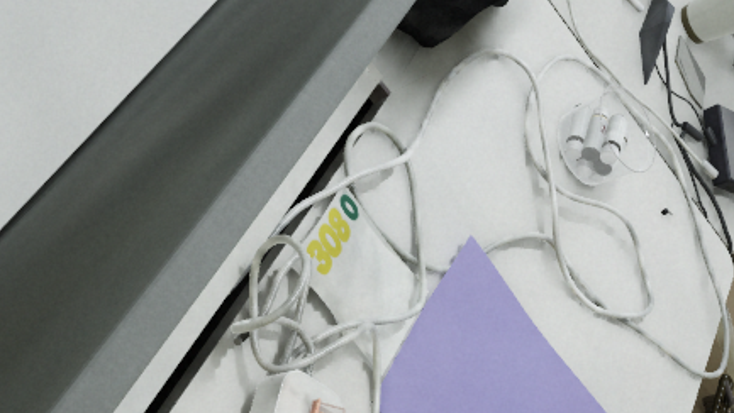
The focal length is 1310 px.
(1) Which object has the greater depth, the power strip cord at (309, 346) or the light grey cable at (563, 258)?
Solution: the light grey cable
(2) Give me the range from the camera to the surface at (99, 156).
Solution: 3.4 ft
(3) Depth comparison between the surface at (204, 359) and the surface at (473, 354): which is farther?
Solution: the surface at (473, 354)
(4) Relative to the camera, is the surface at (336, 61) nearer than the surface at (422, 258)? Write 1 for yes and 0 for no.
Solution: 1
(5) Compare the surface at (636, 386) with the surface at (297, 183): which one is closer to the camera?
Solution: the surface at (297, 183)
